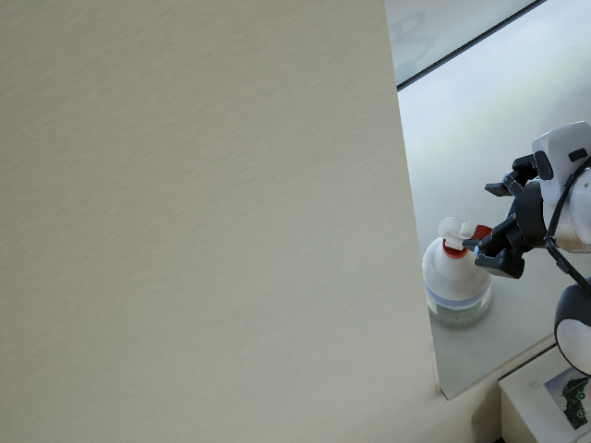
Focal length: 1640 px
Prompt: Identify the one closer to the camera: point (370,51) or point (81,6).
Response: point (81,6)

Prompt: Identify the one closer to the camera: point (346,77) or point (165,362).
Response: point (346,77)

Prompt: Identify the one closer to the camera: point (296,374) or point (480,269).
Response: point (296,374)

